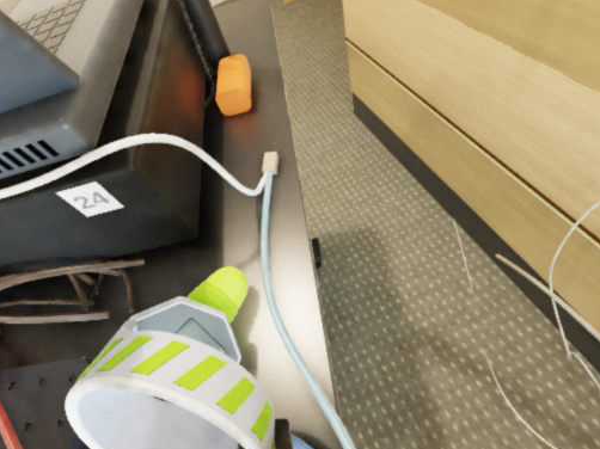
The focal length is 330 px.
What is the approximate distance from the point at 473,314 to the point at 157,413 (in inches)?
35.56

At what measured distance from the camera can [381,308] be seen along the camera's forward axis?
95.0cm

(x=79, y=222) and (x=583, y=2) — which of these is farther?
(x=583, y=2)

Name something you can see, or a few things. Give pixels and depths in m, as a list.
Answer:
- laptop [17,65]: 0.149 m

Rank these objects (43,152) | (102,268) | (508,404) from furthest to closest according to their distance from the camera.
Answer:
(508,404) > (102,268) > (43,152)

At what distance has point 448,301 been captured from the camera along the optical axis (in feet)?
3.050

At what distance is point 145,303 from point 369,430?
29.86 inches

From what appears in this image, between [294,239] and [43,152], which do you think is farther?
[294,239]

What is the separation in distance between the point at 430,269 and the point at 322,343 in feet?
2.788

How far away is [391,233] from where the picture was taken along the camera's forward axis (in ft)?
3.482

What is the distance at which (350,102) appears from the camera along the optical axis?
1410 mm

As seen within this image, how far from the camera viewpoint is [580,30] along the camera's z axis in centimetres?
46.9

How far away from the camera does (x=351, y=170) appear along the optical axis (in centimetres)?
122.0

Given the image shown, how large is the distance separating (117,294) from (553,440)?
0.915 m

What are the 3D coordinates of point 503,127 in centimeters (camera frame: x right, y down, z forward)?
(39.0, -19.4, 67.6)

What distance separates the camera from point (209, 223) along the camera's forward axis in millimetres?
274

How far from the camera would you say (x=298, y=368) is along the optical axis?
200mm

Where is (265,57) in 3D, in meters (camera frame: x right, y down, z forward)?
(-0.045, -0.207, 0.390)
